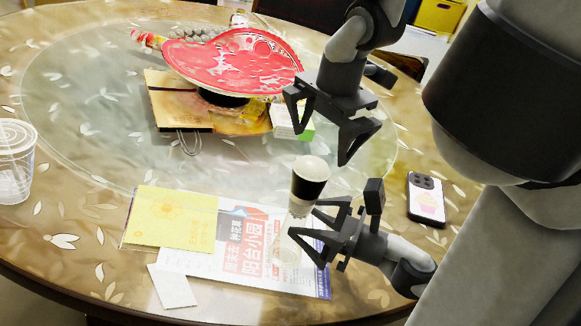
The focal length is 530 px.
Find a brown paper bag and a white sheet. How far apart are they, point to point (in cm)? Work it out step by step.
Brown paper bag: at (182, 98), depth ≈ 117.8 cm
White sheet: at (179, 290), depth ≈ 79.9 cm
Difference in the image plane ≈ 37.3 cm
Depth difference = 117.8 - 79.9 = 37.9 cm
Total distance = √(difference in the image plane² + depth difference²) = √(37.3² + 37.9²) = 53.2 cm
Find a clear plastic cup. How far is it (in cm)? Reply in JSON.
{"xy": [11, 186], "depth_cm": 84.4}
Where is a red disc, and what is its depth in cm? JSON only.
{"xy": [233, 63], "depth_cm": 119.0}
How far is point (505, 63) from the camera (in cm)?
25.7
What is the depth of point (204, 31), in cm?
128.6
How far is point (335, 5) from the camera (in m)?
1.994
